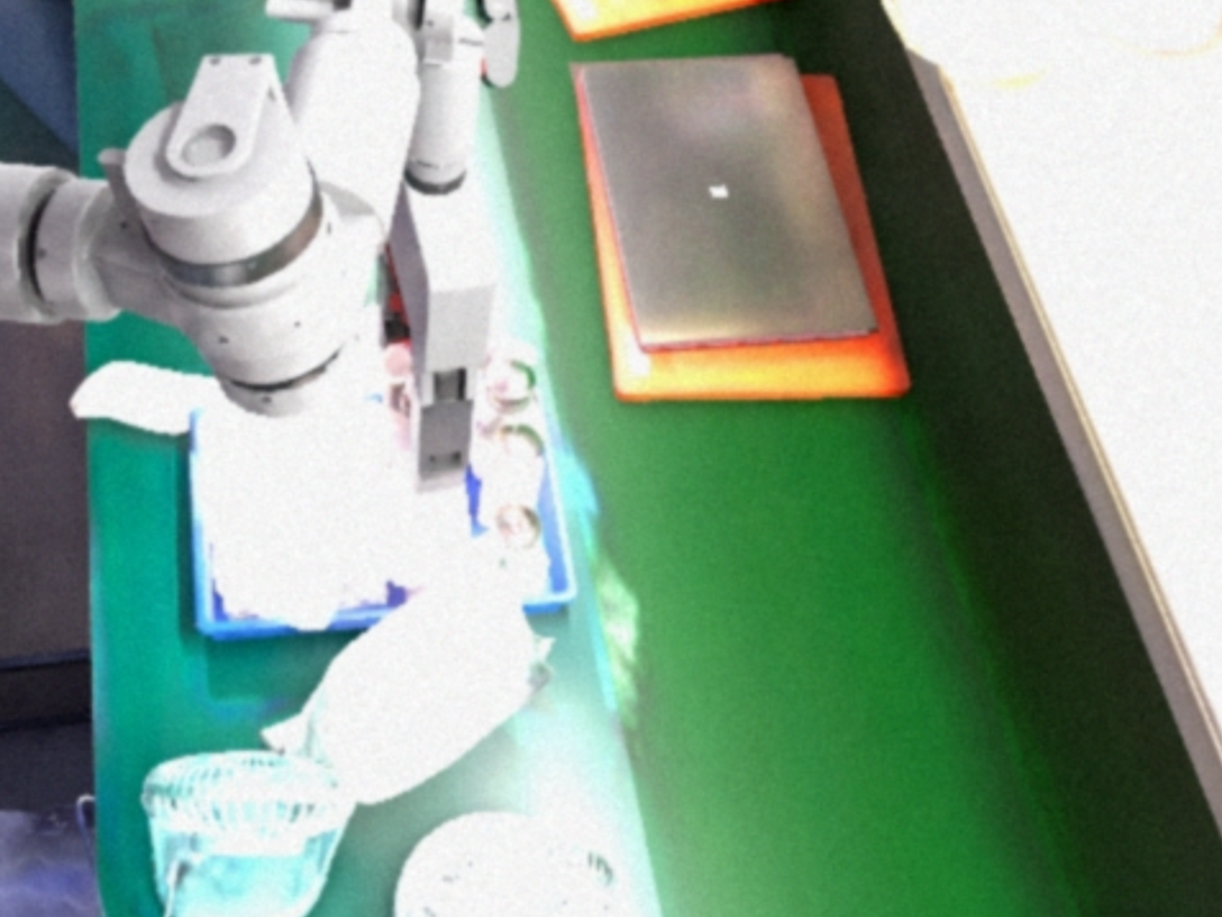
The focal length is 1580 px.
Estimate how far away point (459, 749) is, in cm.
110.1
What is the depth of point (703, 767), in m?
1.239
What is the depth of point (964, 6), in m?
0.984
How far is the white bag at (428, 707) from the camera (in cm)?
119.3
